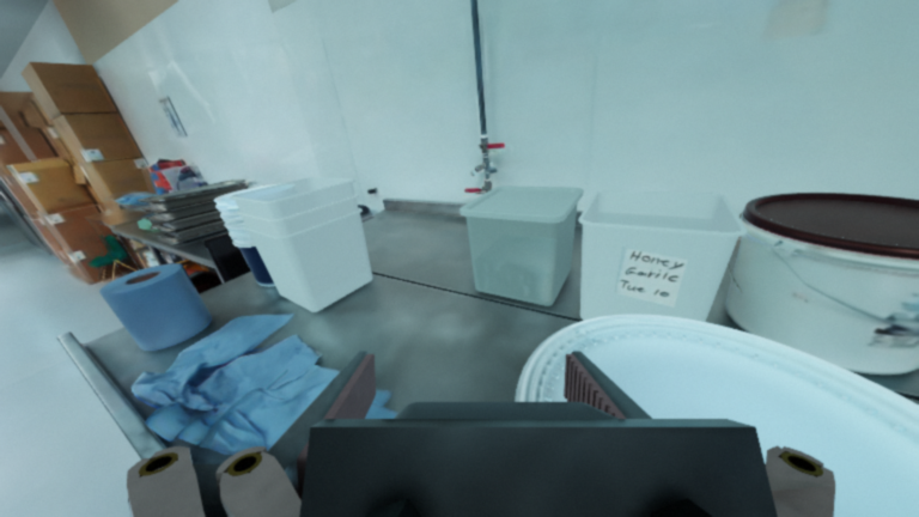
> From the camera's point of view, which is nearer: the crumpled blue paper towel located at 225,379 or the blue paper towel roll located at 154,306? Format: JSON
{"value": "crumpled blue paper towel"}
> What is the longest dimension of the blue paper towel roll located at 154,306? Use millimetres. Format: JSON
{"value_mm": 215}
